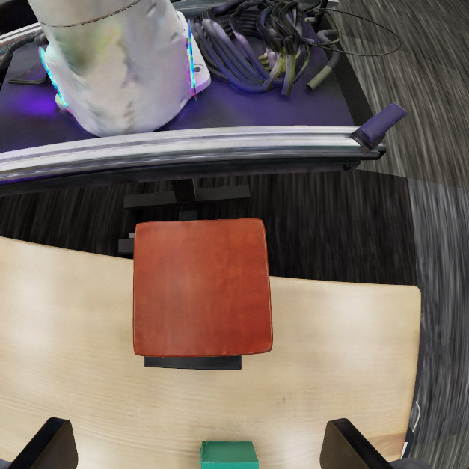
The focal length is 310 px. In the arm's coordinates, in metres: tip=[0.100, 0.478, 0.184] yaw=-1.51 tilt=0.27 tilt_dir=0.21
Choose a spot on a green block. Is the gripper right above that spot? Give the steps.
Green block: pixel (232, 467)
Going straight down, the gripper lands at: (205, 366)
Offset right in the image ≈ 0.021 m
Offset up in the image ≈ -0.079 m
Image right, in the arm's axes = (cos(yaw), sin(yaw)) = (cos(-1.51), sin(-1.51)) = (0.061, -0.998)
Image up, in the arm's axes = (-sin(yaw), cos(yaw)) = (0.998, 0.061)
Move = offset right × image right + offset up × image up = 0.021 × (0.061, -0.998) + (-0.079) × (0.998, 0.061) = (-0.078, -0.026) m
Target = tip + move = (0.100, 0.478) + (-0.078, -0.026) = (0.022, 0.452) m
Length of the move = √((-0.078)² + (-0.026)²) = 0.082 m
Lined up (within 0.02 m)? 0.082 ≥ 0.02, so no
